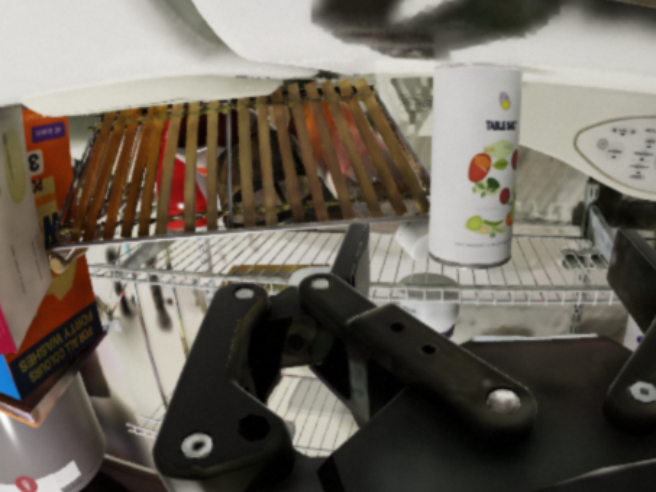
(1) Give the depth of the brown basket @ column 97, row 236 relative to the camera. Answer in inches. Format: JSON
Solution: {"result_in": 19.6}
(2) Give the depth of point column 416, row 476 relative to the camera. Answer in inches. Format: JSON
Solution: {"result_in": 2.5}
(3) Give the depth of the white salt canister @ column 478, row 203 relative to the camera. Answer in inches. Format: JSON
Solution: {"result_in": 7.6}
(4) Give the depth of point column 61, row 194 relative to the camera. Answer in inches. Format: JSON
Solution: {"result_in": 17.5}
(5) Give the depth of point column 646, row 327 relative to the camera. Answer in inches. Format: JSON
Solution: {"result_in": 4.5}
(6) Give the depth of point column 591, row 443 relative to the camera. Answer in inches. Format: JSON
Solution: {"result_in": 2.5}
